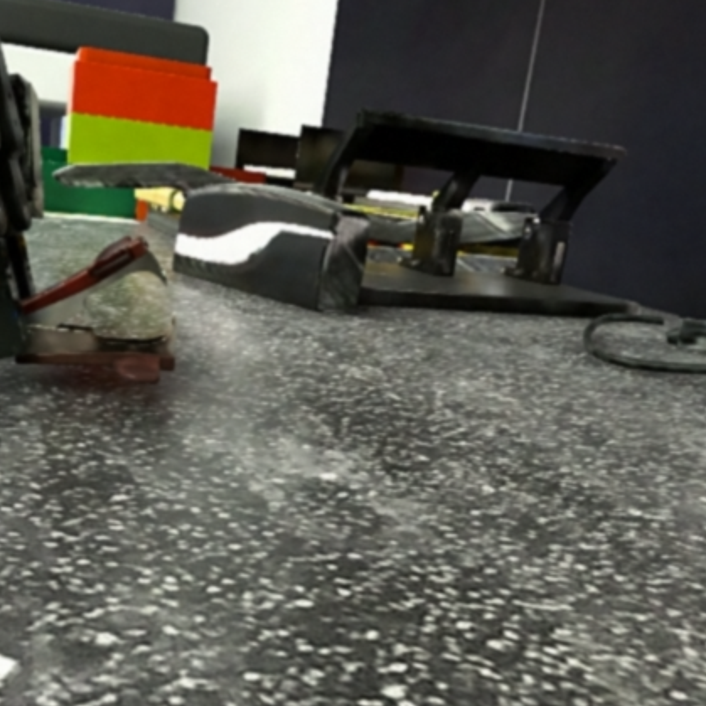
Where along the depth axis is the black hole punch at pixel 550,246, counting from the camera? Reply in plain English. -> Around 26.6in.
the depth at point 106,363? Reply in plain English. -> I'd estimate 9.6in.
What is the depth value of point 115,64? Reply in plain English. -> It's 36.4in away.
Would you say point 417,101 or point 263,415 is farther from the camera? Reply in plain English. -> I think point 417,101.
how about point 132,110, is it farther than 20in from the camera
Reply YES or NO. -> YES
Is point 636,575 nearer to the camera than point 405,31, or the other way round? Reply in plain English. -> Should be point 636,575.
